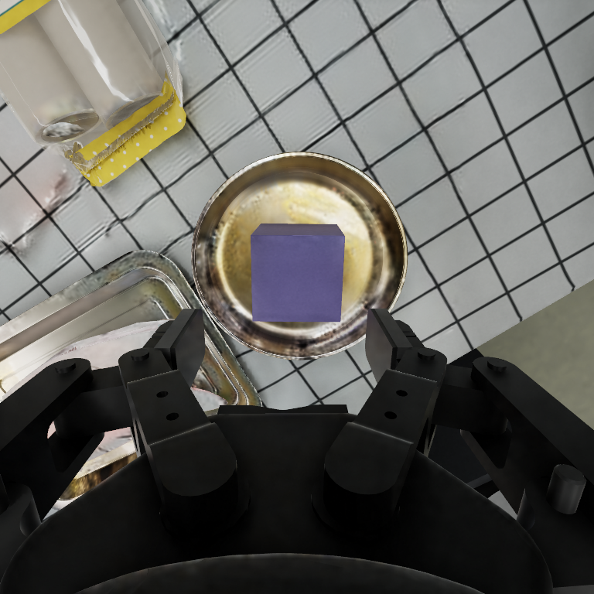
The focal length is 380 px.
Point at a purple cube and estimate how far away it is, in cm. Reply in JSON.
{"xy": [315, 268], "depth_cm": 20.7}
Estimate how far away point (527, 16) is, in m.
0.26
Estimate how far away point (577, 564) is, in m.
0.06
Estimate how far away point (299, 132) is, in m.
0.29
